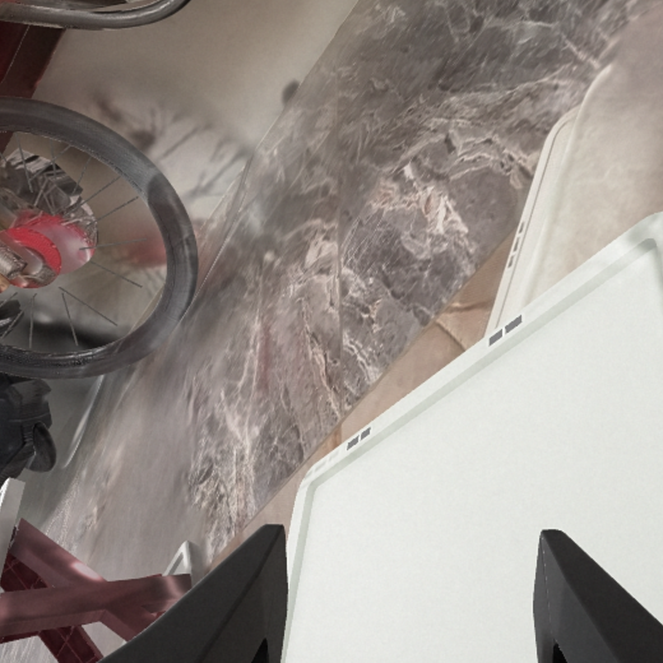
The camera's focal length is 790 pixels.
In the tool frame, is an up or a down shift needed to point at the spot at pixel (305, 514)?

Down.

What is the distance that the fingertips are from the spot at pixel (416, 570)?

0.234 m.

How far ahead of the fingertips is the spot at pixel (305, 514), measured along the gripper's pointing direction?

0.268 m.

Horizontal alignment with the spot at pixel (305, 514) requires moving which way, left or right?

Left.

